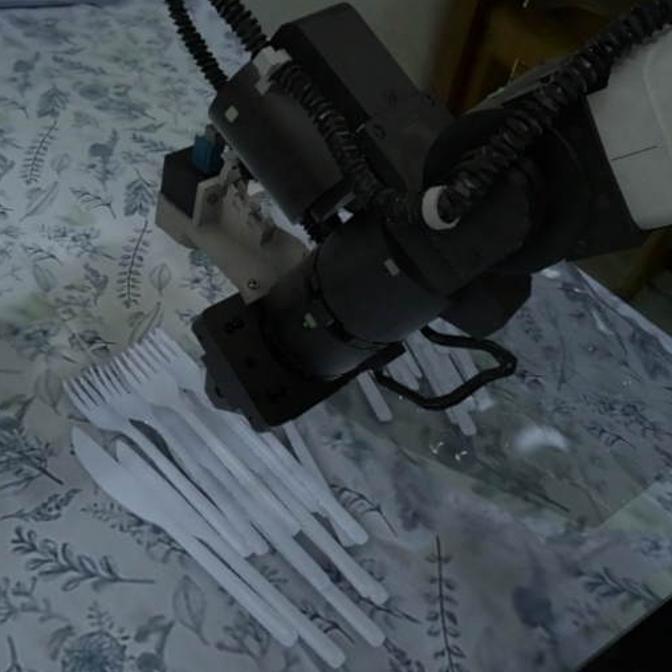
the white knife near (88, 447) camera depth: 47 centimetres.
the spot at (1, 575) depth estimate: 40 centimetres.
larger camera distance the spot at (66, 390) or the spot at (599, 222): The spot at (66, 390).
